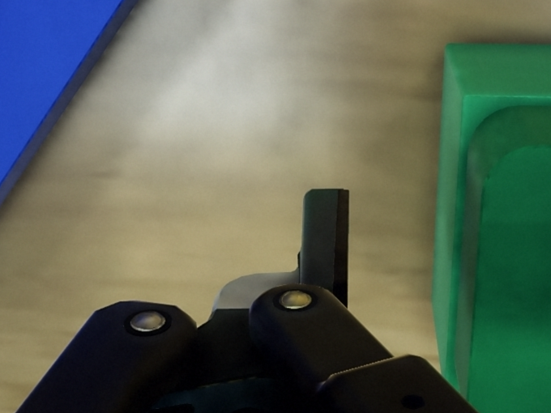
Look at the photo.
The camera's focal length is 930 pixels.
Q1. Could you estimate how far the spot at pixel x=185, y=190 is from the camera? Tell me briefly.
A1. I'd estimate 0.21 meters.

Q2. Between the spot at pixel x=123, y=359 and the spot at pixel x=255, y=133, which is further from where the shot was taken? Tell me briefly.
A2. The spot at pixel x=255, y=133 is the farther one.

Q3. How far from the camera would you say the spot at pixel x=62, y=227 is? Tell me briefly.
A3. That's 0.22 meters.

